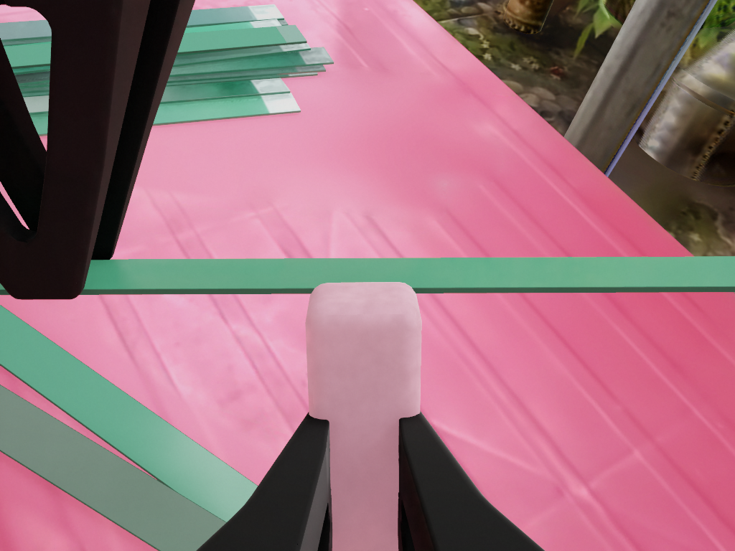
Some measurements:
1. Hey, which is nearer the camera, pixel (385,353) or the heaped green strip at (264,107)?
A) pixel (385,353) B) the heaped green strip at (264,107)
A)
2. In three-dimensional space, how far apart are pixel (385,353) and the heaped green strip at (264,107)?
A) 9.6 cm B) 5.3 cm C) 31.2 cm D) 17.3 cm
C)
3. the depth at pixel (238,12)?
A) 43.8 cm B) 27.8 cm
A)
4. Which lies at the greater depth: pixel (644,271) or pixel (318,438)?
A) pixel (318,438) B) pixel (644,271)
B)
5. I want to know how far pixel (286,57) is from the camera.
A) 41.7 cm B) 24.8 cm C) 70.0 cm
A)
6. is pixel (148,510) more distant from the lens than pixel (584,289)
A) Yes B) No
A)
